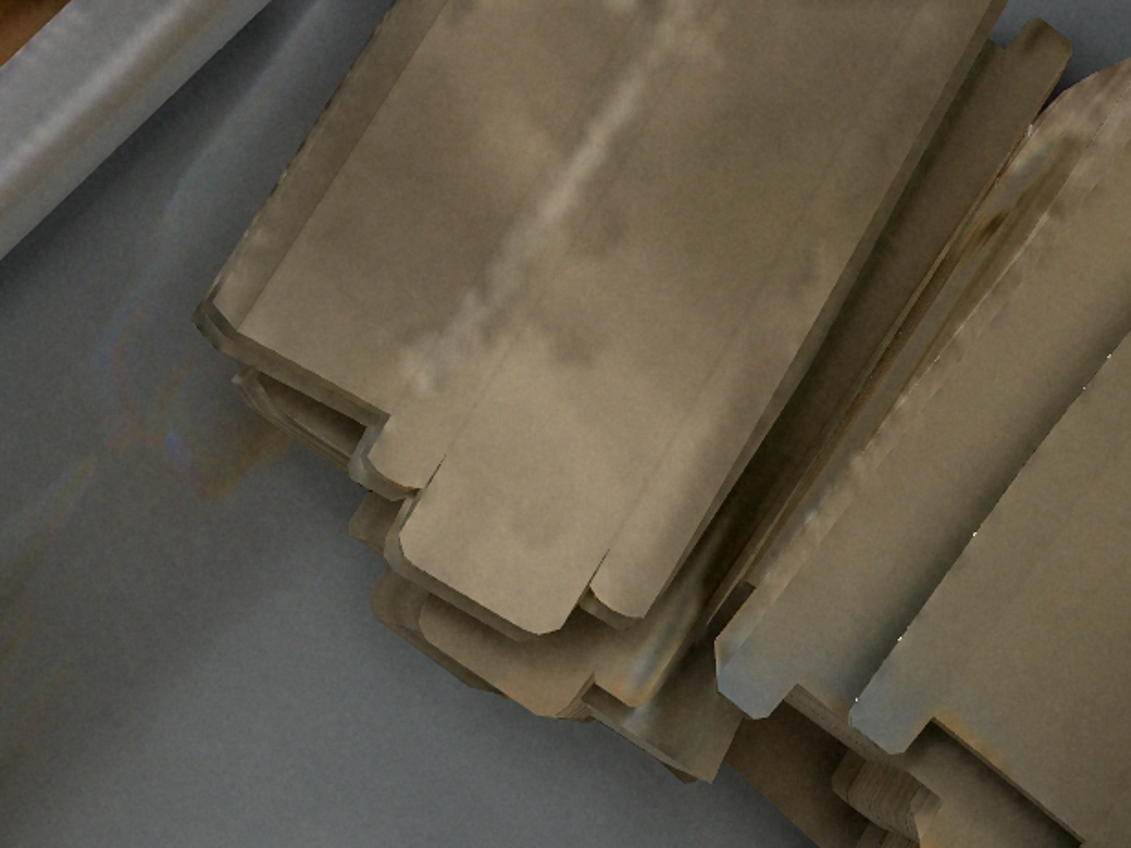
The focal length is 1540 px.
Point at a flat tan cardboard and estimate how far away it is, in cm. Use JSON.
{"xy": [685, 239], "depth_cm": 22.0}
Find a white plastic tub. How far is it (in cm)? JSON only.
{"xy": [44, 105], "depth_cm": 20.5}
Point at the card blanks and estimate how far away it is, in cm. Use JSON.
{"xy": [379, 487], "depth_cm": 21.6}
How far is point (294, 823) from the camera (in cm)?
28.8
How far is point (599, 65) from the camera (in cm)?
22.5
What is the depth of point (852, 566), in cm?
21.5
